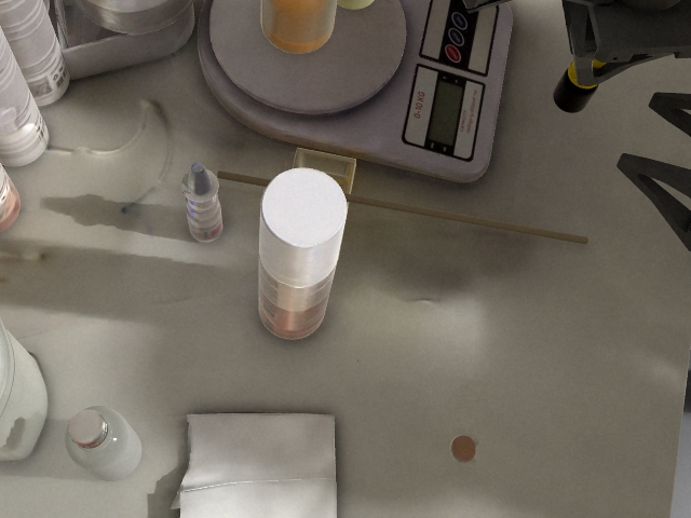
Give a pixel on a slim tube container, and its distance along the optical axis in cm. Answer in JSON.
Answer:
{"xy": [207, 219], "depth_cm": 62.4}

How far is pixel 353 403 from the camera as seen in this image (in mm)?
631

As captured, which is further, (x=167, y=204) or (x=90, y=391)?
(x=167, y=204)

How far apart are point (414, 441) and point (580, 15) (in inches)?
11.75

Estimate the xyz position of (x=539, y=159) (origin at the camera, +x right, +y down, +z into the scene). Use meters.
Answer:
(0.151, -0.078, 0.710)

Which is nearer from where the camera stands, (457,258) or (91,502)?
(91,502)

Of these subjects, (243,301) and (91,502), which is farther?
(243,301)

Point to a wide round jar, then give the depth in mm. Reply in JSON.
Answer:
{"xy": [112, 19], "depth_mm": 652}

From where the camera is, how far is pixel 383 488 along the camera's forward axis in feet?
2.012

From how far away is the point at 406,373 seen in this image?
0.642 m

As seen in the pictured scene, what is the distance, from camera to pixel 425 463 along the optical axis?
0.621 m

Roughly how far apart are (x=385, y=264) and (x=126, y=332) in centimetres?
19.1

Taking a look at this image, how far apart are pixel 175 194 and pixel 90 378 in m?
0.147

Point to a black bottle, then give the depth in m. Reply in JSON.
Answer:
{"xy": [571, 98], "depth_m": 0.617}

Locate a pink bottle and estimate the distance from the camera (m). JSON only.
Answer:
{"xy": [302, 311], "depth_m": 0.577}

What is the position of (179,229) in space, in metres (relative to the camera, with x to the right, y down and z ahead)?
(-0.121, -0.022, 0.663)

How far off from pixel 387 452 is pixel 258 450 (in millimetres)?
88

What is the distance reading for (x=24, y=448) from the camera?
582 mm

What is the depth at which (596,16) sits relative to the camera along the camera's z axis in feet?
1.617

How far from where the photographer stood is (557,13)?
75.8cm

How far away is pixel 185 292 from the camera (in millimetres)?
647
